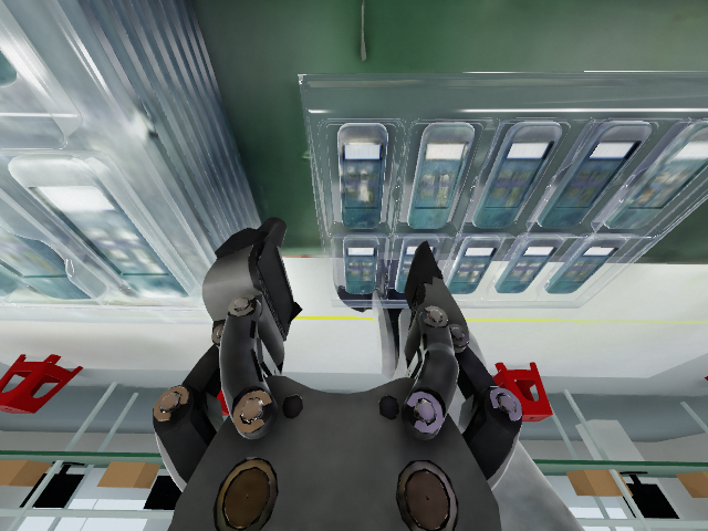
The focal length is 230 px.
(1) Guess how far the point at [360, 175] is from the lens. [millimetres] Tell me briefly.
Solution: In camera coordinates, the point at [360, 175] has a depth of 272 millimetres.
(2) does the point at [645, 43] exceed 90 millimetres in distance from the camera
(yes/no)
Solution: yes
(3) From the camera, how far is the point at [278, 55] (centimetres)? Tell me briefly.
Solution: The camera sees the point at [278, 55] at a depth of 20.9 centimetres.
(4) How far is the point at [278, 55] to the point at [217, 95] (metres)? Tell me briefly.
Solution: The point at [278, 55] and the point at [217, 95] sit about 0.072 metres from each other.
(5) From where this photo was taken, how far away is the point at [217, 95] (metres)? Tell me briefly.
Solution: The estimated depth of the point at [217, 95] from the camera is 0.228 metres.
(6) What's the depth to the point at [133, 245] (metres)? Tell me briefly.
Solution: The distance from the camera to the point at [133, 245] is 0.176 metres.
